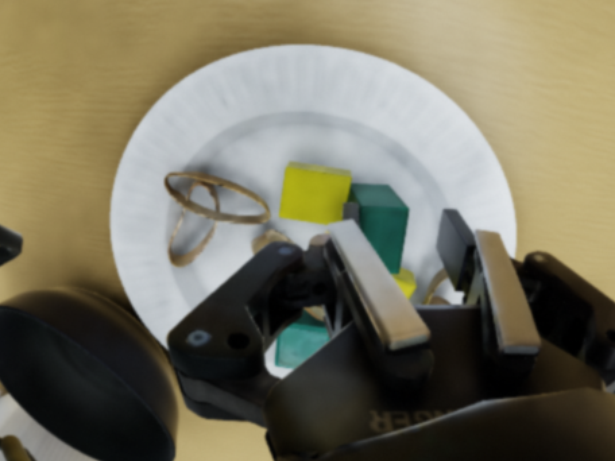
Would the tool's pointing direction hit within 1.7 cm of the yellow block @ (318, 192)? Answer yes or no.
No
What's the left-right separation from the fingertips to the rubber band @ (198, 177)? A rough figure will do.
Left 0.10 m
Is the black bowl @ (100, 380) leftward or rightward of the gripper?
Left
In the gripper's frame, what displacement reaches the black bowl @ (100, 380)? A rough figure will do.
Left 0.24 m, then down 0.17 m, then forward 0.01 m
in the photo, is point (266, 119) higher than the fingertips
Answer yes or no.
Yes
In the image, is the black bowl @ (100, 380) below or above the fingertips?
Below
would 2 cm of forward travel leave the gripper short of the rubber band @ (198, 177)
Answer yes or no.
No
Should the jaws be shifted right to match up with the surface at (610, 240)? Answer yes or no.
Yes
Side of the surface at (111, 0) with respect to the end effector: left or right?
Left
